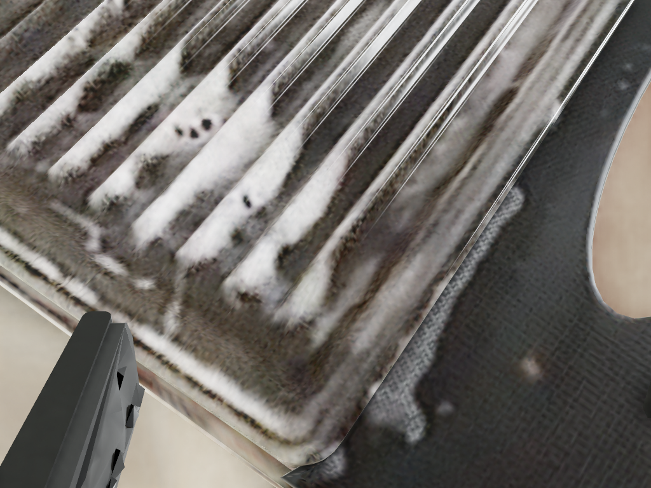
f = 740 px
Input: Pixel (25,47) — depth?
A) 6 inches
B) 11 inches
C) 19 inches
Output: A
Input: Which is further off, pixel (191,335) or pixel (258,70)?
A) pixel (191,335)
B) pixel (258,70)
Output: B
Input: From where this photo was taken, how far away is pixel (64,93)?
A) 1 inch
B) 4 inches
C) 6 inches
D) 2 inches
Output: C
Input: which is nearer, pixel (514,481) or pixel (291,267)
A) pixel (291,267)
B) pixel (514,481)
Output: B
Input: Find the depth of pixel (159,359).
A) 8 inches
B) 5 inches
Output: B
